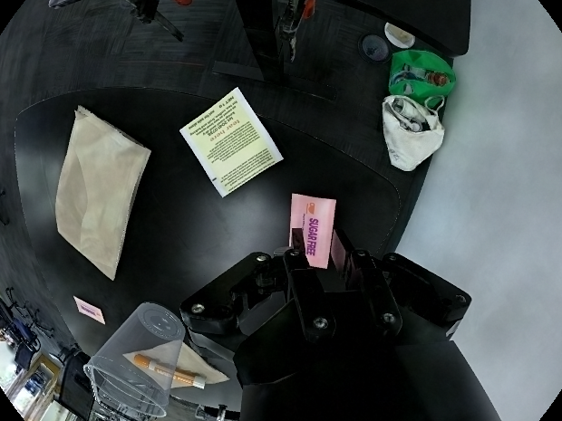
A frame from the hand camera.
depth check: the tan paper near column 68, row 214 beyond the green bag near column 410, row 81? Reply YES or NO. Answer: NO.
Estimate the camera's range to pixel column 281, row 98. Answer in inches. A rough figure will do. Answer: It's 41 in away.
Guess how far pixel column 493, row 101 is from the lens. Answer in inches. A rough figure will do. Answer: I'd estimate 22 in.
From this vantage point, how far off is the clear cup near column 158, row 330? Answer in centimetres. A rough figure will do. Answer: Approximately 19 cm.
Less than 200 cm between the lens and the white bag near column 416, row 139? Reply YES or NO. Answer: YES.
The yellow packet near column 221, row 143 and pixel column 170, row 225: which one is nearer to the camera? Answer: The yellow packet near column 221, row 143 sits closer.
